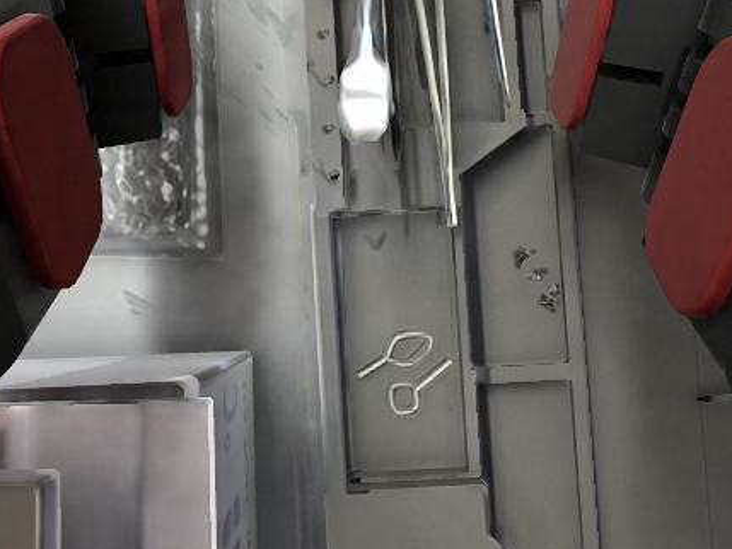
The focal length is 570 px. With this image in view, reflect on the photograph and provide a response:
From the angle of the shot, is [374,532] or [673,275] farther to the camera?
[374,532]

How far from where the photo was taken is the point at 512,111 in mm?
183

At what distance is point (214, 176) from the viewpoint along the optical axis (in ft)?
0.62

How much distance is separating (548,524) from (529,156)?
0.12m

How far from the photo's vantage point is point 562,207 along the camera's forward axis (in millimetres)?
188

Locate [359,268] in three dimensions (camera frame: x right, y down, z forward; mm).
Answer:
(-2, -2, 188)

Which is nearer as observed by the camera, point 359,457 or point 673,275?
point 673,275

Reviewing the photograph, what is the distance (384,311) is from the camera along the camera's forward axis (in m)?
0.19

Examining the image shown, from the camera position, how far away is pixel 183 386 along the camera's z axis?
0.11m

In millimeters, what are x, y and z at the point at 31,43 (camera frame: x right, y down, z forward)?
(-41, -29, 68)

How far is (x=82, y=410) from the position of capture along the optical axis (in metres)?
0.11

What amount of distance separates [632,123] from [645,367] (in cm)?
9.6

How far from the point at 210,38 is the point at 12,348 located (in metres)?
0.15

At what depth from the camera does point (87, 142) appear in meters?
0.09

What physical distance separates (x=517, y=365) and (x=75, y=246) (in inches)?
5.67

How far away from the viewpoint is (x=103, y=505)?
4.31 inches

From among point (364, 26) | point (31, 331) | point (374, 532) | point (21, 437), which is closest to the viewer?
point (31, 331)
